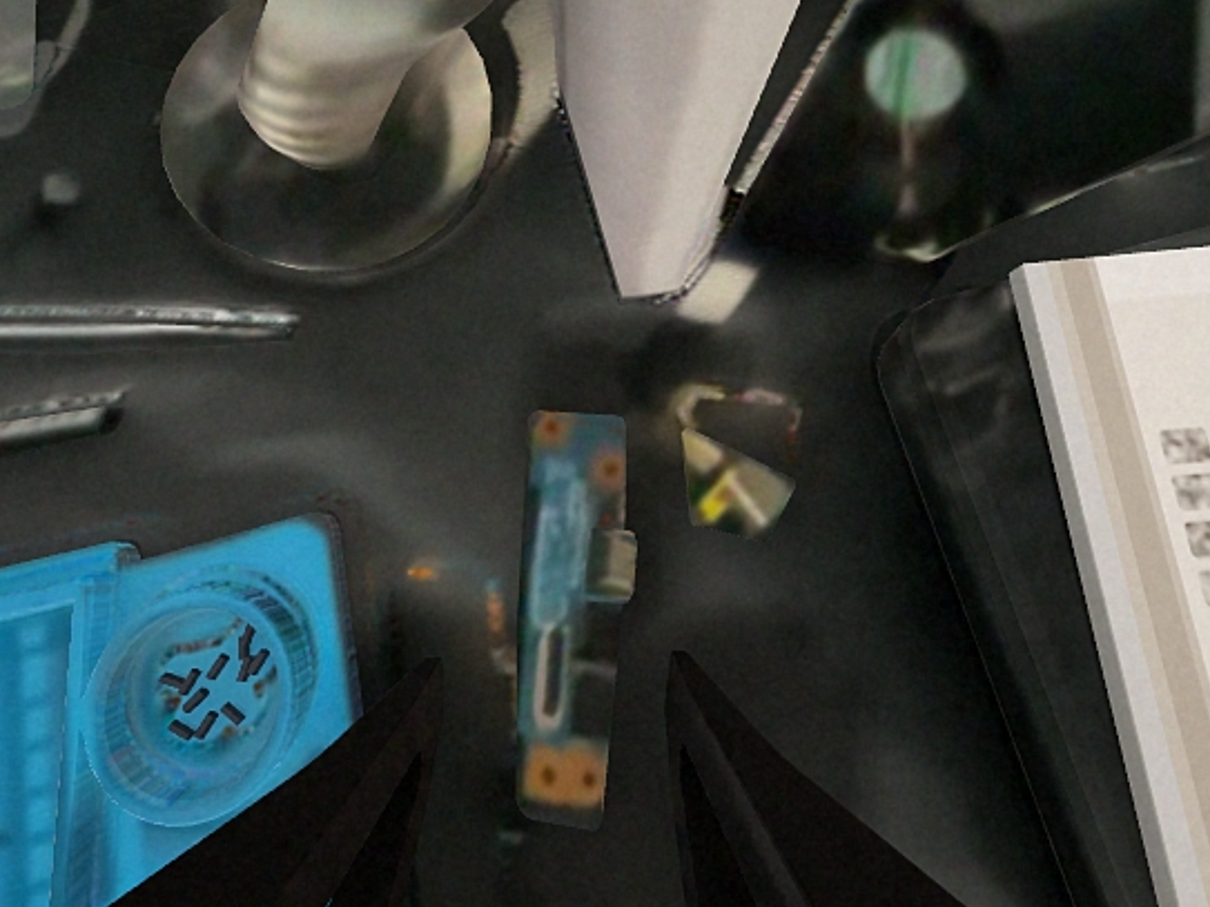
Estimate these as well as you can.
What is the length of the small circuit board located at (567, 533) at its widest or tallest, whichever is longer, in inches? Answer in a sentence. In the real world, the longest dimension of the small circuit board located at (567, 533) is about 3.1 inches.
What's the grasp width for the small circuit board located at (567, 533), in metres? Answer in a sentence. To fit around the small circuit board located at (567, 533), the fingers should spread 0.021 metres.
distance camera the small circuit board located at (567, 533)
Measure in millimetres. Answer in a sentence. The distance between the lens and the small circuit board located at (567, 533) is 116 millimetres.
